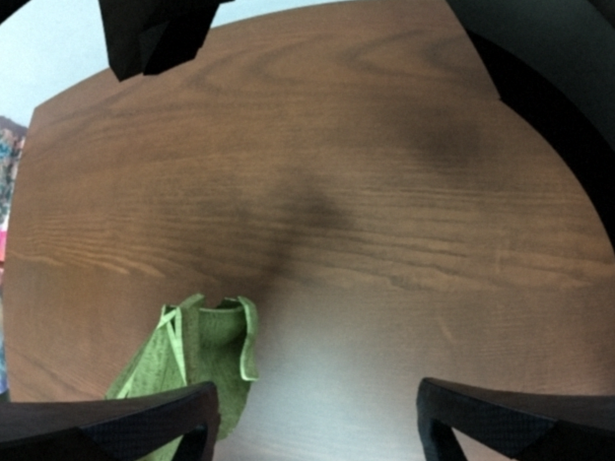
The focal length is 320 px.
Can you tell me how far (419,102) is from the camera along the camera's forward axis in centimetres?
28.9

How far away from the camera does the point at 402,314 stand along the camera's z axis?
0.265 m

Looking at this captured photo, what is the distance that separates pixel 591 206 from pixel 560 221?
0.149ft

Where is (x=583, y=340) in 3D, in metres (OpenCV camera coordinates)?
(0.263, 0.104, 0.212)

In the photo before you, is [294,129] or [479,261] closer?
[479,261]

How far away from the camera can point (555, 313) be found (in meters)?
0.226

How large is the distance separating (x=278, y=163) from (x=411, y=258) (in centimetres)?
16.0

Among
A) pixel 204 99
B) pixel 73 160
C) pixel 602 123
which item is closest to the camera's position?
pixel 602 123

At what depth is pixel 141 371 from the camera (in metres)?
0.126

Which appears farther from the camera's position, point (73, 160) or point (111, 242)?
point (73, 160)

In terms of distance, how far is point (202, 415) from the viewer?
0.073 m

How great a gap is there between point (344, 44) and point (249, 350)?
0.329m

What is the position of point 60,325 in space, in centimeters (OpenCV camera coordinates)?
(-38.5, 14.8, 38.0)

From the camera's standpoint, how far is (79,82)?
46.5 cm

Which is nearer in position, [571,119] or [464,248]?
[571,119]

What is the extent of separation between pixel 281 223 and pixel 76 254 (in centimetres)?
32.8

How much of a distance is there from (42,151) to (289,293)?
573mm

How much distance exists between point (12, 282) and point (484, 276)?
2.548 ft

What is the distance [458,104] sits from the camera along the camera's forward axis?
0.278 m

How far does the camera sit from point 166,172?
1.170ft

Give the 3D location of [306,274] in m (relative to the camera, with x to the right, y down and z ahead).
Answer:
(-0.001, 0.040, 0.293)

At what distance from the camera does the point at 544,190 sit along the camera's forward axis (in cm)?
24.5

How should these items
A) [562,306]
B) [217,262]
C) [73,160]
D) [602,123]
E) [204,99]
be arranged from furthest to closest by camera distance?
[73,160]
[204,99]
[217,262]
[562,306]
[602,123]
